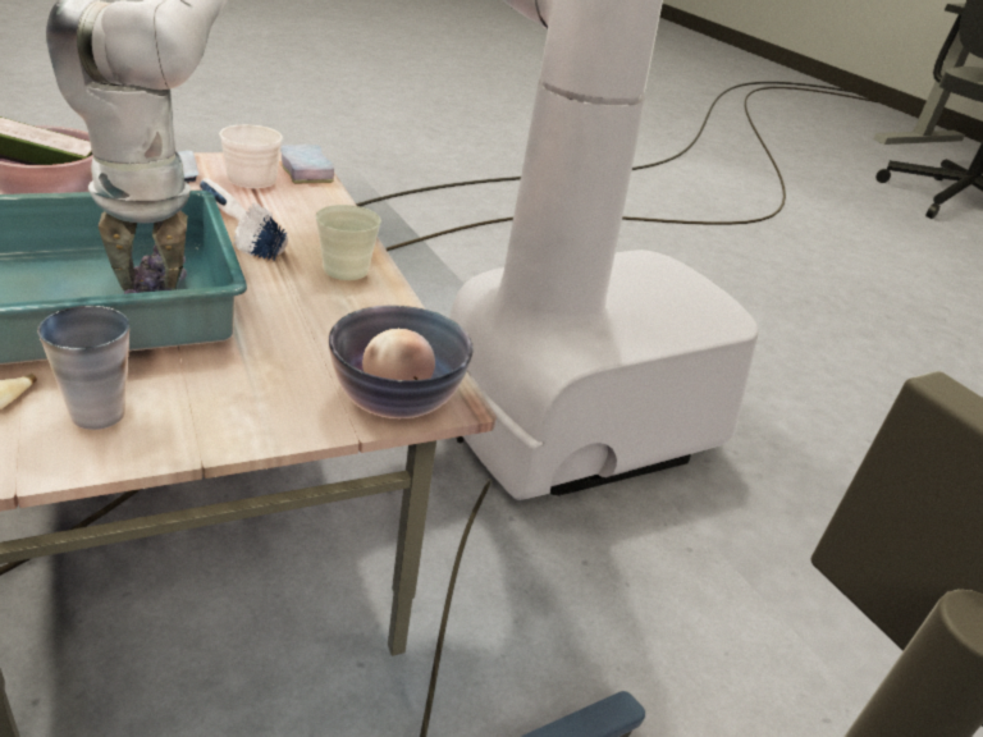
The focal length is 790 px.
From this photo, how wide is the cream round container at pixel (263, 152)?
(a) 15 centimetres
(b) 3 centimetres
(c) 5 centimetres
(d) 8 centimetres
d
Need the dark grey cup at pixel (79, 369)'s length.
(a) 23 centimetres
(b) 11 centimetres
b
How wide is the green cup at pixel (353, 256), for grasping purposes?
(a) 7 centimetres
(b) 5 centimetres
(c) 3 centimetres
(d) 2 centimetres
a
Measure longest side of the green cup at pixel (353, 256).
(a) 7 centimetres
(b) 11 centimetres
b
